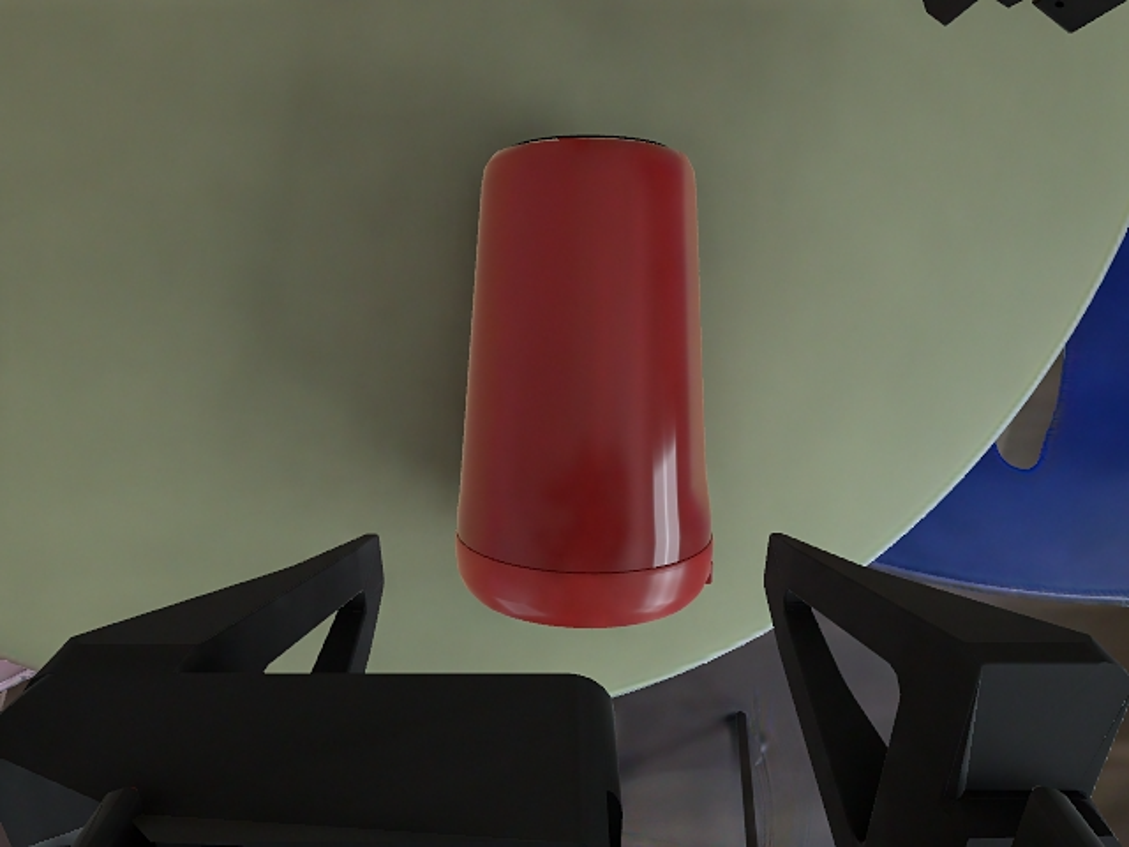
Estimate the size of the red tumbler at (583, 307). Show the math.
Physical size ≈ 12.1 cm
Opposite edges: (583, 134), (583, 571)
Size in the image = 571 - 134 = 437 px
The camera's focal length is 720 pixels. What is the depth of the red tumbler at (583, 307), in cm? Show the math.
Distance = focal length * physical size / size in the image = 720 * 12.1 / 437 = 19.9 cm
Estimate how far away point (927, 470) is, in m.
0.327
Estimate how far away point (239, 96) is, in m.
0.230
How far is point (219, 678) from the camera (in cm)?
8.5
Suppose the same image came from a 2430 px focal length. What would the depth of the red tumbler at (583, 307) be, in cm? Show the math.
Distance = focal length * physical size / size in the image = 2430 * 12.1 / 437 = 67.3 cm
